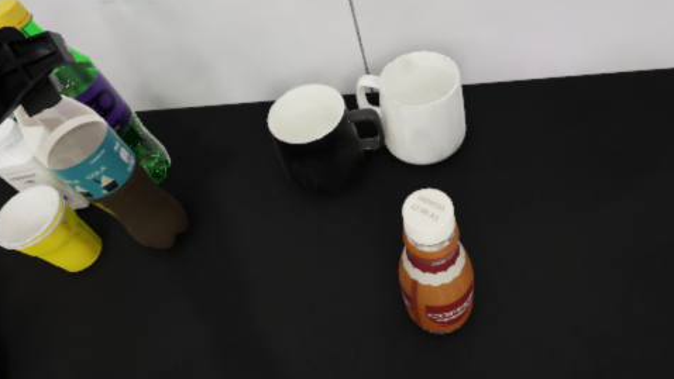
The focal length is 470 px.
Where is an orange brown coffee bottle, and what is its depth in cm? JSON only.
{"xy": [434, 245], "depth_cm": 30.0}
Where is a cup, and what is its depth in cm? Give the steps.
Position in the image: (322, 117)
Endpoints: (277, 100), (360, 169)
Span in the image = √((360 - 277)² + (169 - 100)²) = 108 px
True span ≈ 11.9 cm
Distance = focal length · true span / span in the image = 470 · 11.9 / 108 = 51.8 cm
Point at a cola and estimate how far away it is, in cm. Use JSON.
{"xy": [160, 217], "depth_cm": 48.9}
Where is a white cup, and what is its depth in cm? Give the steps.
Position in the image: (436, 128)
Endpoints: (393, 59), (445, 158)
Span in the image = √((445 - 393)² + (158 - 59)²) = 112 px
True span ≈ 12.1 cm
Distance = focal length · true span / span in the image = 470 · 12.1 / 112 = 50.8 cm
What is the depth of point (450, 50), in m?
0.541
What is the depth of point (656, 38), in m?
0.504
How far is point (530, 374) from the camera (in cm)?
38.3
